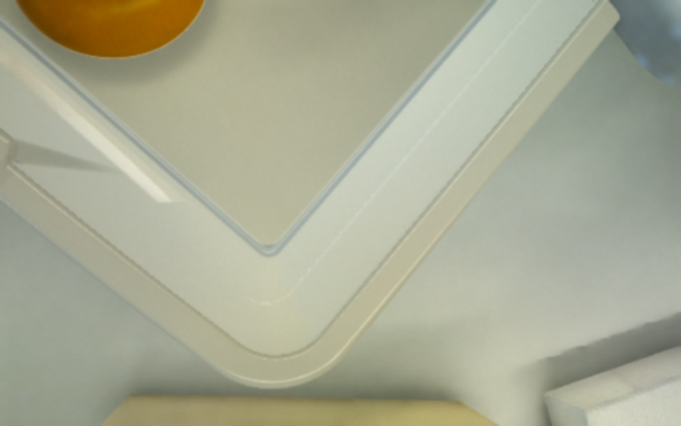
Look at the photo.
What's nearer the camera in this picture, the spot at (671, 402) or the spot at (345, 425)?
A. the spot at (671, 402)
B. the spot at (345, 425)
B
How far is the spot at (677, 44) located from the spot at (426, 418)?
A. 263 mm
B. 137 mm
B
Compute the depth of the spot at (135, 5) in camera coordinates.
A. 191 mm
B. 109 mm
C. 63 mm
A
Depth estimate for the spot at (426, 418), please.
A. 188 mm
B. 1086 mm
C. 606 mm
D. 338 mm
A
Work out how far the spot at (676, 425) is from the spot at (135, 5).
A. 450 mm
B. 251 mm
B
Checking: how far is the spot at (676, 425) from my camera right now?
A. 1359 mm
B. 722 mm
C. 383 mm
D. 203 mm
D
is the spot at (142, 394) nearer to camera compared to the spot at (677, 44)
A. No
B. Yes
A
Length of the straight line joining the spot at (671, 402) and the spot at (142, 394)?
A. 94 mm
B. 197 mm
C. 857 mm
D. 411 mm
B
